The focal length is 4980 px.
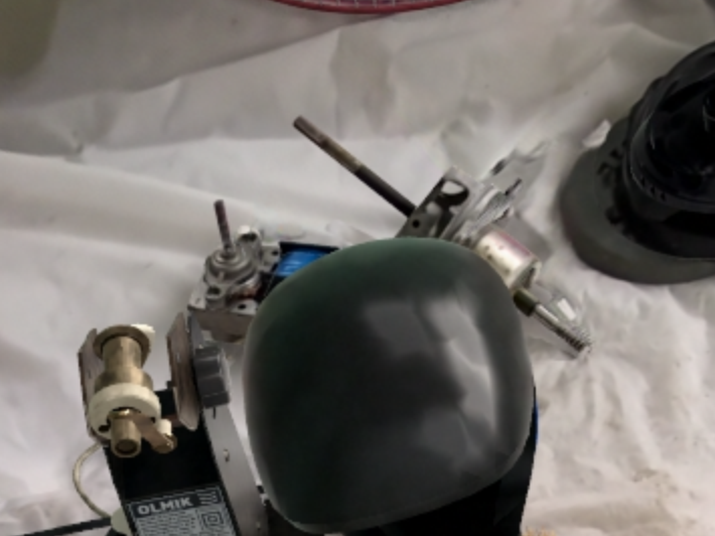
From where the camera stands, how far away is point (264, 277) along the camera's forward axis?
106.91 inches

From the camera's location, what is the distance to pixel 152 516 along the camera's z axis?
8.217 feet

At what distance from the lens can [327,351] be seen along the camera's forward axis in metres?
1.86

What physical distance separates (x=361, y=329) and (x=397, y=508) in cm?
6.9

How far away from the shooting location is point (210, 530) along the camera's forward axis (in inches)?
98.97

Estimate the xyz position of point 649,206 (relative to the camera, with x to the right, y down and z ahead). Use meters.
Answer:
(0.159, -0.033, 2.715)

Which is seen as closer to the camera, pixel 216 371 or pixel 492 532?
pixel 492 532

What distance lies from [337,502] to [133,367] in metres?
0.54

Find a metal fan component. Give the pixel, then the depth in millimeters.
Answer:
(466,204), 2664 millimeters

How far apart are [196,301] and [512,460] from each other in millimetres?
859

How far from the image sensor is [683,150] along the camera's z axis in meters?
2.71

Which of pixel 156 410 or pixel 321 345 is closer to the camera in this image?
pixel 321 345

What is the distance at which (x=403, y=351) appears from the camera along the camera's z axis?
185.8 centimetres

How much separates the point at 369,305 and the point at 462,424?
60 millimetres

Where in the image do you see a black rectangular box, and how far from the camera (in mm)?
(190, 440), 2515 mm

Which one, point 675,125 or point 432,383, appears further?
point 675,125

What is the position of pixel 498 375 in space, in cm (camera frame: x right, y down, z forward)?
(5.3, 4.0, 187.0)

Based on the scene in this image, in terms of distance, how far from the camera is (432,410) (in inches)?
72.87

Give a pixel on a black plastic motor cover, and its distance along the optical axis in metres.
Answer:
[685, 136], 2.715 metres

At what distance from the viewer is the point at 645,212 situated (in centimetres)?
271.5
